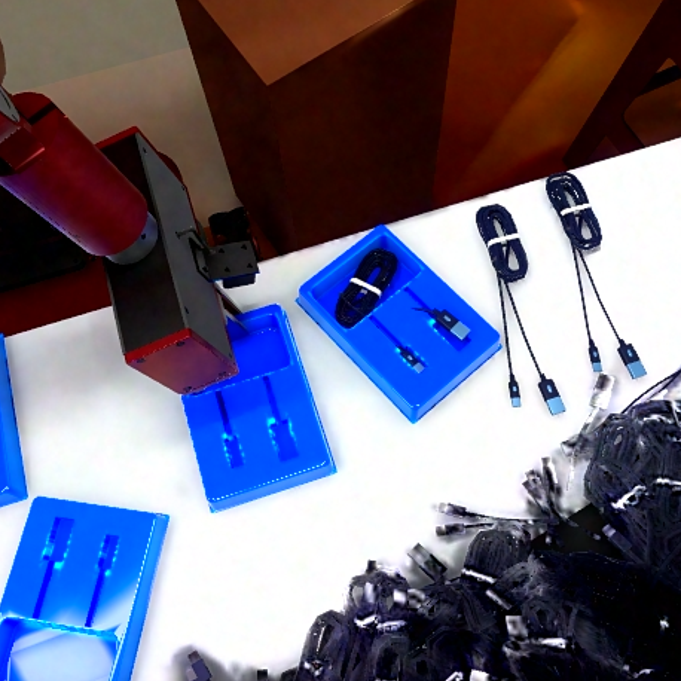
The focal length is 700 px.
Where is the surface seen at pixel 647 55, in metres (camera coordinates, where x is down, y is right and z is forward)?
(-0.498, 0.539, 1.241)

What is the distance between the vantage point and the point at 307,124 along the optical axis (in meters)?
1.047

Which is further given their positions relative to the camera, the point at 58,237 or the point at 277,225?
the point at 277,225

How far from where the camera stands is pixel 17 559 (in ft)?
1.628

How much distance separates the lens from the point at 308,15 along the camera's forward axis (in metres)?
0.984

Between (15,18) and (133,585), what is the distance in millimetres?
1801

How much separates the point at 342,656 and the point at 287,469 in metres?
0.134

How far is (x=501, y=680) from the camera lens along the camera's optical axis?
1.286ft

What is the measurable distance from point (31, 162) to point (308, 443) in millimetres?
275

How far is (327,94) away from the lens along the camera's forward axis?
1.025 meters

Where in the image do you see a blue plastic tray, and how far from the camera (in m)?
(247, 452), 0.520 m

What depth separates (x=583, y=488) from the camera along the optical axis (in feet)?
1.688

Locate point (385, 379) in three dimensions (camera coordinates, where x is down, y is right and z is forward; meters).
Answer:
(0.031, 0.035, 0.539)

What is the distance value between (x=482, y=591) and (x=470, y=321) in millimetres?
204

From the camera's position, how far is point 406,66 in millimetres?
1091

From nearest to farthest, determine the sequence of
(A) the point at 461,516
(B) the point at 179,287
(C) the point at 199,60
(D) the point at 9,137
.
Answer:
(D) the point at 9,137 < (B) the point at 179,287 < (A) the point at 461,516 < (C) the point at 199,60

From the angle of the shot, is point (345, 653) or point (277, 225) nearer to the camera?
point (345, 653)

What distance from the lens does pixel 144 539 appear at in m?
0.498
